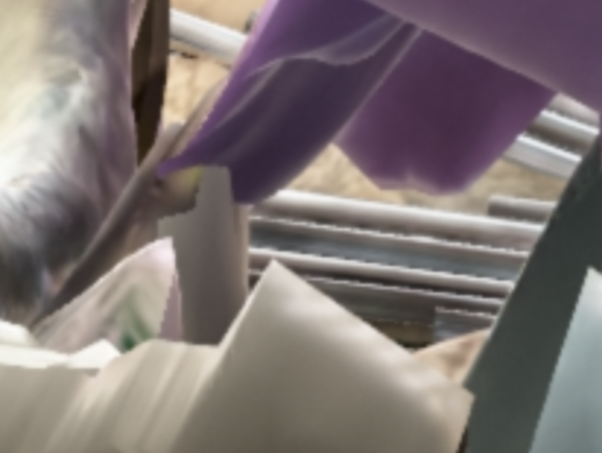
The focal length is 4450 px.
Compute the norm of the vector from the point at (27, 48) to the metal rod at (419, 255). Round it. 60 cm.
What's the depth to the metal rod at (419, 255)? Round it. 163 cm.
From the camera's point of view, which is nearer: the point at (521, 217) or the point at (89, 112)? The point at (89, 112).
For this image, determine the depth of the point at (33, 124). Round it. 101 cm.
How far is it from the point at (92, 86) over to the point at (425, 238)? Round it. 62 cm.
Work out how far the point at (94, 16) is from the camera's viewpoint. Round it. 105 cm.
